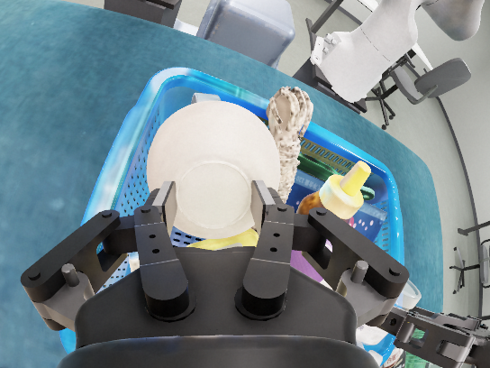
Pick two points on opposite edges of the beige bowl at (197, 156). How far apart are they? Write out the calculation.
Physical size ≈ 10.1 cm
Edge pixels: (213, 101), (213, 238)
Apparent size = 238 - 101 = 137 px
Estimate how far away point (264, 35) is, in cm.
53.4
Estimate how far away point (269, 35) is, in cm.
53.1
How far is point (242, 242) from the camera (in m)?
0.192
